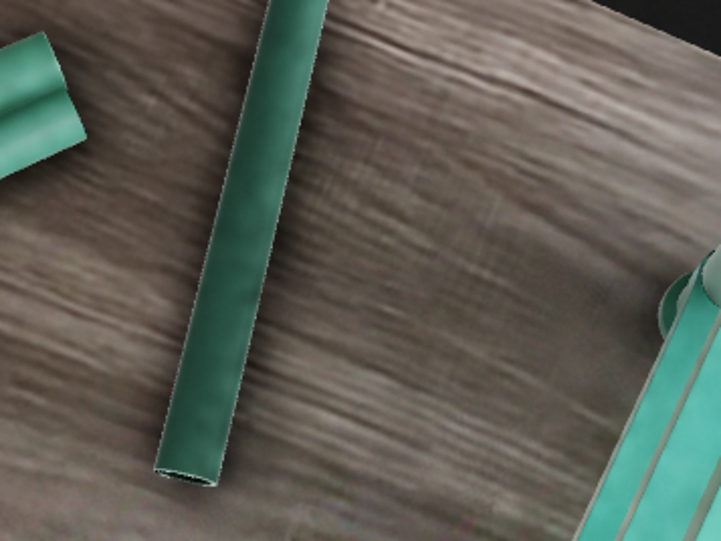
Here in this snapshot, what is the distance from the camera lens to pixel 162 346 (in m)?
1.023

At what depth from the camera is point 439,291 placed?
103.0 cm

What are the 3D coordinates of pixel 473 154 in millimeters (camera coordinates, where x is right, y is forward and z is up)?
(38, 1039, 39)

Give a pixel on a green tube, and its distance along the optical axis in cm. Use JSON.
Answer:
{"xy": [217, 376], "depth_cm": 100.2}

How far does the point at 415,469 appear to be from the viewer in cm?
101.9

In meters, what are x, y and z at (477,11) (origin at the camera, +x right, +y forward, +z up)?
(0.039, 1.049, 0.087)

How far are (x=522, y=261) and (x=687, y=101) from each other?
0.078 meters

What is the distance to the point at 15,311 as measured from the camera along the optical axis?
3.357 feet

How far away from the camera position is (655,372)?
95.8 cm

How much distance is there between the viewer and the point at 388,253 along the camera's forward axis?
1032mm

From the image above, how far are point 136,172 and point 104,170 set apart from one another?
11mm

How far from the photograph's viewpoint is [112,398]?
3.343ft

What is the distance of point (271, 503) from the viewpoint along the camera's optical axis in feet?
3.329
